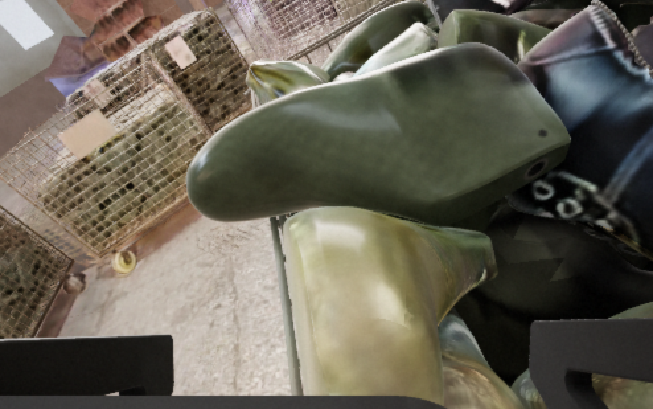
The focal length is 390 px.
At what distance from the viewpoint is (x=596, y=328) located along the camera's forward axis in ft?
0.238

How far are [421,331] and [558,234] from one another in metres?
0.232

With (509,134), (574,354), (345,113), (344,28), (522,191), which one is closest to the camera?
(574,354)

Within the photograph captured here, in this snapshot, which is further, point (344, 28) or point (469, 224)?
point (344, 28)

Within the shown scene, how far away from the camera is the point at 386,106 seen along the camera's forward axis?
0.270 metres

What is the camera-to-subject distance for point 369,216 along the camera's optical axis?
0.532 ft

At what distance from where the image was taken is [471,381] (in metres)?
0.175

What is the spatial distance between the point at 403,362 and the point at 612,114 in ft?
0.800

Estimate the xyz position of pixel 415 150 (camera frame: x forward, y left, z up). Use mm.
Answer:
(254, -58, 35)

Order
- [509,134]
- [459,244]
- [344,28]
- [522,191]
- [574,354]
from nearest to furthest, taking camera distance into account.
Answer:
1. [574,354]
2. [459,244]
3. [509,134]
4. [522,191]
5. [344,28]

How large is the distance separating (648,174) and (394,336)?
0.715ft

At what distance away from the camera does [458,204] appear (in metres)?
0.244

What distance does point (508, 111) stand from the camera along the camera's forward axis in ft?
0.851

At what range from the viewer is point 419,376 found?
3.81 inches

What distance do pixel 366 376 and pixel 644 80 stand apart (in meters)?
0.265

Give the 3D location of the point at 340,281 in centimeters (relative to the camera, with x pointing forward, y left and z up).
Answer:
(11.3, -0.4, -2.2)

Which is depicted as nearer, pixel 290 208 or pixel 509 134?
pixel 509 134

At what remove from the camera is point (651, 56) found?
31.2cm

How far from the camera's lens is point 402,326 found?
4.01 inches

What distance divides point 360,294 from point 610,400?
98 millimetres

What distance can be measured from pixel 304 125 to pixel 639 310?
0.226m

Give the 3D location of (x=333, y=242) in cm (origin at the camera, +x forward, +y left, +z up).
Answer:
(13.2, -0.3, -1.3)

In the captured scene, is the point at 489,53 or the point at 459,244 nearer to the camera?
the point at 459,244
